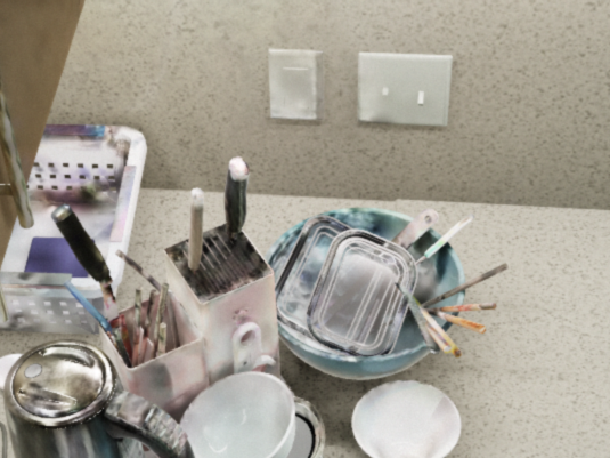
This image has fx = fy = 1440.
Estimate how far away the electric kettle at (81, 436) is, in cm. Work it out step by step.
True span ≈ 18.0 cm
Opposite edges: (14, 456), (167, 413)
Apparent span = √((167 − 14)² + (456 − 413)²) = 159 px
Distance from the camera = focal length × true span / apparent span = 1440 × 18.0 / 159 = 163.0 cm
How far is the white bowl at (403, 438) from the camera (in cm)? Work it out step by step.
True span ≈ 12.7 cm
Opposite edges: (352, 426), (460, 426)
Apparent span = 460 − 352 = 108 px
Distance from the camera = focal length × true span / apparent span = 1440 × 12.7 / 108 = 169.3 cm
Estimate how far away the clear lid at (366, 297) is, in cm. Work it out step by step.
True span ≈ 11.9 cm
Opposite edges: (316, 278), (406, 312)
Apparent span = √((406 − 316)² + (312 − 278)²) = 96 px
Distance from the camera = focal length × true span / apparent span = 1440 × 11.9 / 96 = 178.5 cm
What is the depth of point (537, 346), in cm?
184.1
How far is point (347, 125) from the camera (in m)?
1.93
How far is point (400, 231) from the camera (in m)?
1.87
